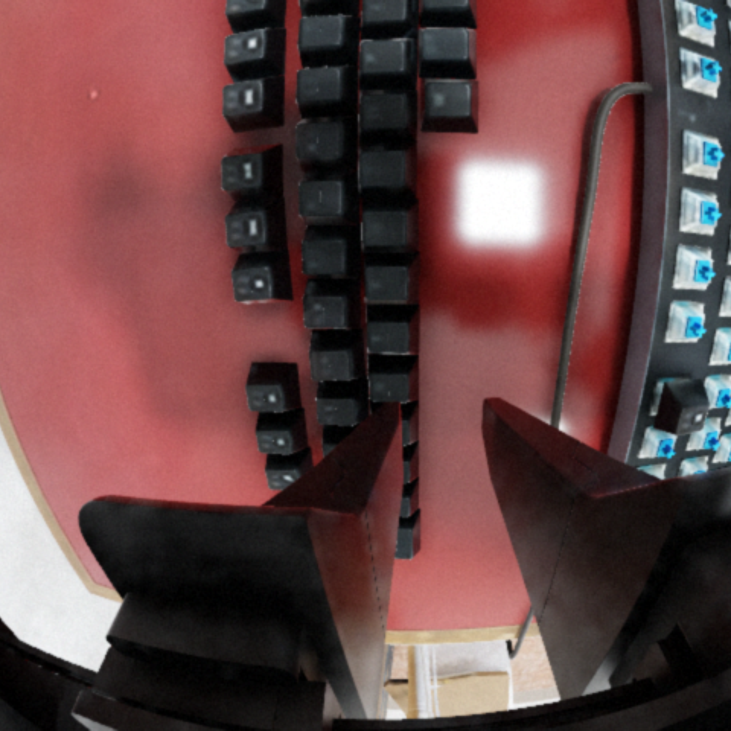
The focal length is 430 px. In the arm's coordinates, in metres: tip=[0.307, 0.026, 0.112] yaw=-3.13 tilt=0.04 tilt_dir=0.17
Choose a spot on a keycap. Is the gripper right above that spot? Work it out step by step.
Keycap: pixel (320, 153)
Where the gripper would land: (435, 355)
Error right in the image ≈ -0.034 m
Error up in the image ≈ 0.070 m
Image right, in the arm's axes = (cos(yaw), sin(yaw)) = (cos(-3.13), sin(-3.13)) = (-1.000, -0.012)
Image up, in the arm's axes = (-sin(yaw), cos(yaw)) = (0.012, -1.000)
Move = error right * image right + error up * image up = -0.034 * (-1.000, -0.012) + 0.070 * (0.012, -1.000) = (0.035, -0.070) m
Goal = tip + move = (0.307, 0.026) + (0.035, -0.070) = (0.342, -0.044) m
Length of the move = sqrt(0.035^2 + (-0.070)^2) = 0.078 m
Lined up (within 0.02 m)? 0.078 >= 0.02, so no
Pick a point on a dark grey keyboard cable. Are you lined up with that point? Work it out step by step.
Dark grey keyboard cable: pixel (588, 192)
Where the gripper would land: (435, 355)
Error right in the image ≈ 0.050 m
Error up in the image ≈ 0.058 m
Image right, in the arm's axes = (cos(yaw), sin(yaw)) = (cos(-3.13), sin(-3.13)) = (-1.000, -0.012)
Image up, in the arm's axes = (-sin(yaw), cos(yaw)) = (0.012, -1.000)
Move = error right * image right + error up * image up = 0.050 * (-1.000, -0.012) + 0.058 * (0.012, -1.000) = (-0.049, -0.059) m
Goal = tip + move = (0.307, 0.026) + (-0.049, -0.059) = (0.258, -0.033) m
Length of the move = sqrt((-0.049)^2 + (-0.059)^2) = 0.077 m
Lined up (within 0.02 m)? 0.077 >= 0.02, so no
